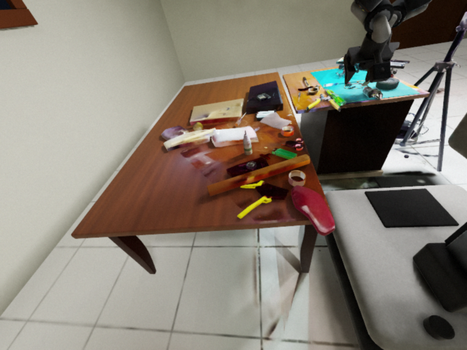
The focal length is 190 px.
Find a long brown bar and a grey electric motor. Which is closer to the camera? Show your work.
Long brown bar: at (252, 175), depth ≈ 50.8 cm
Grey electric motor: at (378, 95), depth ≈ 71.9 cm
Depths: 50.8 < 71.9
Answer: long brown bar
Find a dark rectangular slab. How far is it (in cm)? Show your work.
Position in the image: (255, 103)
Edges: (247, 99), (280, 95)
Apparent size = √((280 - 247)² + (99 - 95)²) = 33 px
Actual size ≈ 15.4 cm
Depth = focal length × actual size / apparent size = 190 × 15.4 / 33 = 88.7 cm
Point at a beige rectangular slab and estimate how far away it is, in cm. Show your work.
Position in the image: (202, 114)
Edges: (191, 117), (243, 109)
Apparent size = √((243 - 191)² + (117 - 109)²) = 53 px
Actual size ≈ 24.5 cm
Depth = focal length × actual size / apparent size = 190 × 24.5 / 53 = 87.8 cm
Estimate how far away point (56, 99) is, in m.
1.039
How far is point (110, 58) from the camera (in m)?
1.452
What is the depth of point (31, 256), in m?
0.880
